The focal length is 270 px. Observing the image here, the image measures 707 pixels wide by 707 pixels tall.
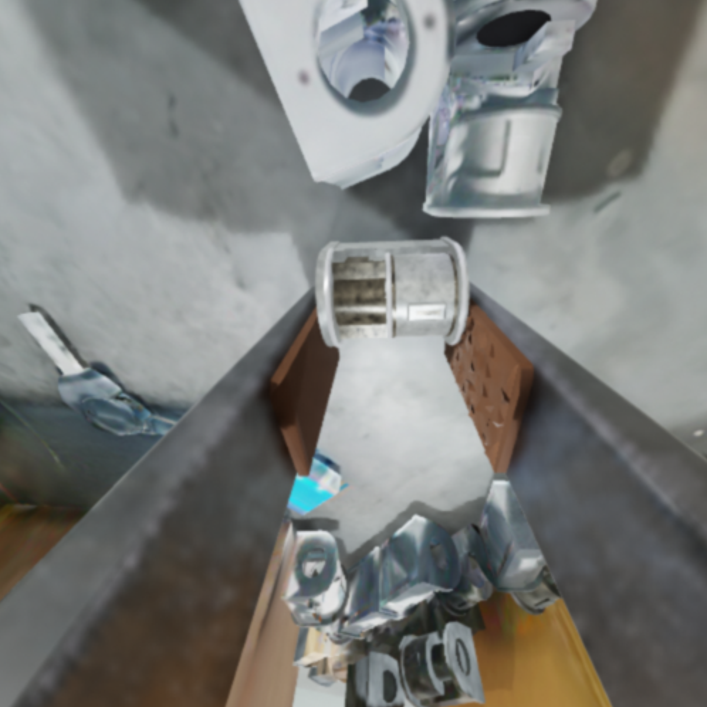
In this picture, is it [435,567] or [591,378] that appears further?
[435,567]

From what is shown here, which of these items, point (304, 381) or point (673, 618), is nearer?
point (673, 618)

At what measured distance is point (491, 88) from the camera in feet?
0.195

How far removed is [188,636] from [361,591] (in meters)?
0.199

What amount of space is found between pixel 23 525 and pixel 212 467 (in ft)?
0.789

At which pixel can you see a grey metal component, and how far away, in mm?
[313,550], 174 mm

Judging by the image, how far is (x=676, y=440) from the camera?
0.077 ft

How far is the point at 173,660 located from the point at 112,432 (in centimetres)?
14.6

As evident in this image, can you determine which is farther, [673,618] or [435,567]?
[435,567]

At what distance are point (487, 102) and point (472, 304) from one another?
0.172 feet

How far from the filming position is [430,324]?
0.220 ft

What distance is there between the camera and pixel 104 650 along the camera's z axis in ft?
0.067

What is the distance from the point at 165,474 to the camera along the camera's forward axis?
29mm

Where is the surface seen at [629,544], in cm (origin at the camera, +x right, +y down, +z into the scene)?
(2.7, 1.8, 2.3)

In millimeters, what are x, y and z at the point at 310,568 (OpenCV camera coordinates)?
(-23, 136, 181)

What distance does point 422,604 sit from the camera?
20.3cm

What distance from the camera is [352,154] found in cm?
4.5

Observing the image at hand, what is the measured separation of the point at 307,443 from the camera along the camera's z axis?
0.056 metres
